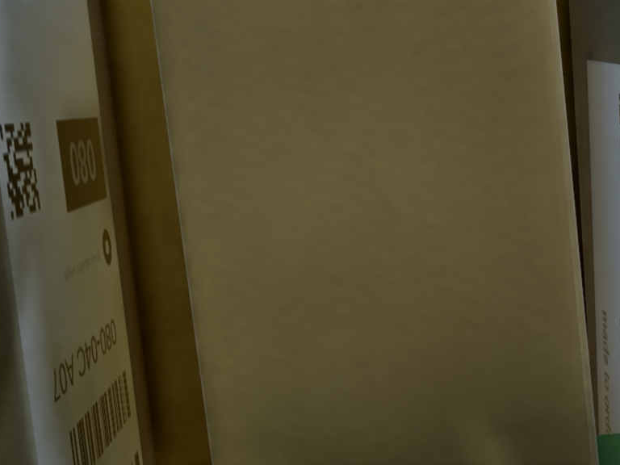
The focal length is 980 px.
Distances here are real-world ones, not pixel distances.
- how far is it pixel (485, 370) to pixel (44, 291)
- 9.5 centimetres.
- ok so pixel (13, 295) and pixel (485, 370), which one is further away from the camera in this shot
- Pixel (13, 295).
- Which is closest to the camera between pixel (38, 254) and pixel (476, 201)?
- Pixel (476, 201).
- which one closer to camera, pixel (44, 291) or pixel (372, 63)?
- Pixel (372, 63).
- Estimate the distance from the camera to pixel (454, 90).
- 12.0 centimetres.
- What's the as-the-crow-flies distance from pixel (38, 254) to pixel (372, 63)?
- 9.0 centimetres.
